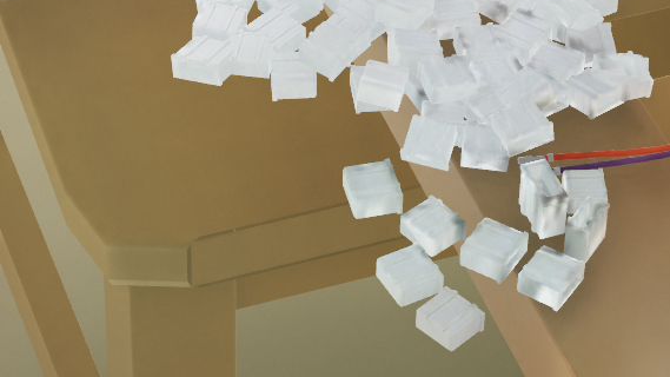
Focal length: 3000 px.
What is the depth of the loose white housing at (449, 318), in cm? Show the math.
True size ≈ 1.1 cm
Edge pixels: (427, 302), (473, 335)
Apparent size = √((473 - 427)² + (335 - 302)²) = 57 px
Distance from the camera = focal length · true size / apparent size = 3000 · 1.1 / 57 = 57.9 cm
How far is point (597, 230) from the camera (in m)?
0.581
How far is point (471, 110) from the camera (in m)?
0.608
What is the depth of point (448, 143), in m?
0.594
